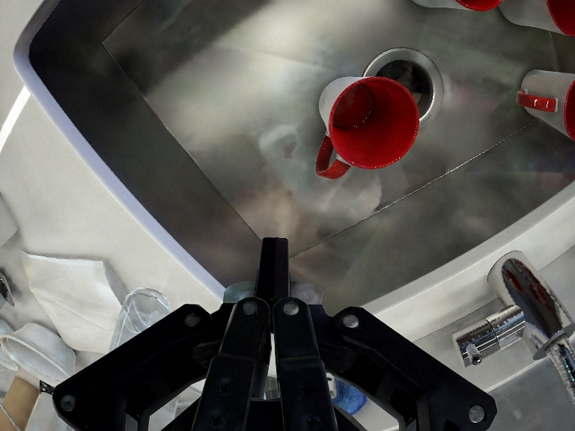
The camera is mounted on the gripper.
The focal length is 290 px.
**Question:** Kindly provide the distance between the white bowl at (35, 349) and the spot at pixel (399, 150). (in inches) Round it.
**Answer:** About 20 inches.

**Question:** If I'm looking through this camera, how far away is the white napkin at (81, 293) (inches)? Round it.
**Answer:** I'd say 10 inches.

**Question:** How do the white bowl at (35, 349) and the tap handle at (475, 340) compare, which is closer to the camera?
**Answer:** The nearer one is the tap handle.

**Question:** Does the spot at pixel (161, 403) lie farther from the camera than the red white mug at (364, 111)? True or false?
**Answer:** false

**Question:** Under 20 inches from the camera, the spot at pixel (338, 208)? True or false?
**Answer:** true

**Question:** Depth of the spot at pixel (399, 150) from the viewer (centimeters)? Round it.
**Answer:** Around 27 centimeters.

